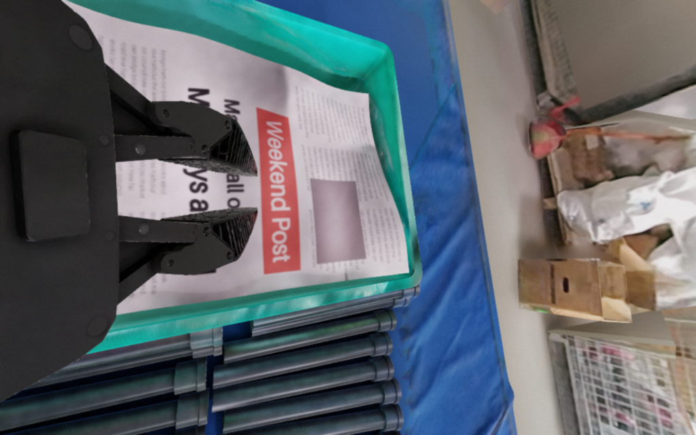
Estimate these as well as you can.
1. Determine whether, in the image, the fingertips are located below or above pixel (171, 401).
above
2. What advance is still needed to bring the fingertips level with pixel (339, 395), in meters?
approx. 0.157 m
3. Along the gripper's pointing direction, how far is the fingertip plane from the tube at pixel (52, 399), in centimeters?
approx. 1.0 cm
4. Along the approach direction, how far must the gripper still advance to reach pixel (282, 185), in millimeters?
approx. 57 mm
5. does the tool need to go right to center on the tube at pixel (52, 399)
no
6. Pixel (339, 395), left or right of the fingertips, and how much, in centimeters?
right: 4.2 cm
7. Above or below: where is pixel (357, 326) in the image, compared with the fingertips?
below
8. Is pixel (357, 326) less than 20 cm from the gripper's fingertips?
no
